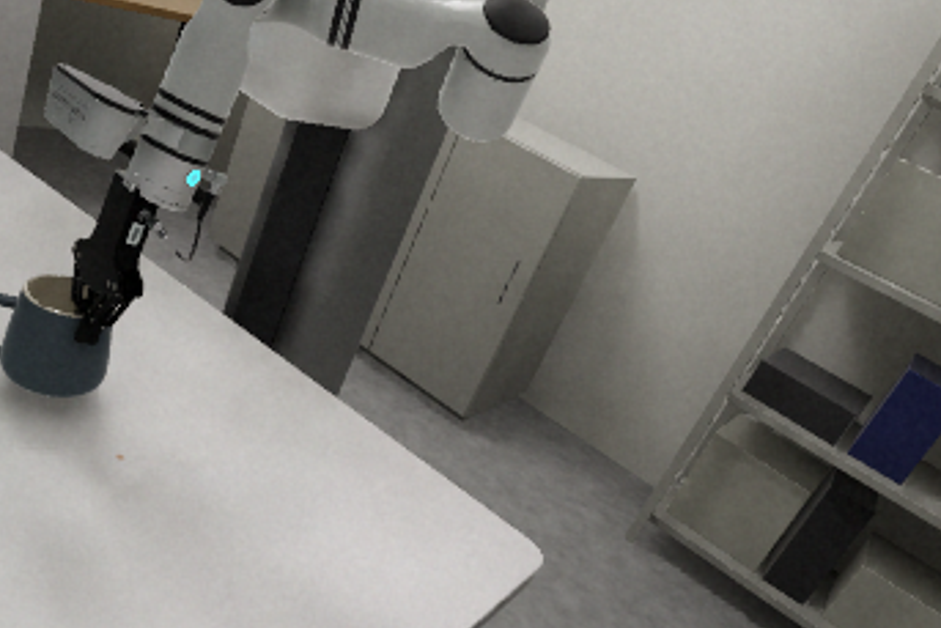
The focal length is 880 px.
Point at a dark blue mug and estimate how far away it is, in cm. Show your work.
Pixel: (42, 349)
Opposite edges: (38, 274), (38, 394)
Apparent span = 394 - 274 = 120 px
Physical span ≈ 10.9 cm
Distance from the camera = focal length · physical span / apparent span = 880 · 10.9 / 120 = 79.9 cm
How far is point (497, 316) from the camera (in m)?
2.592
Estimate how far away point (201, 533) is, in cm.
72.9
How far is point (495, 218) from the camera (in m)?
2.542
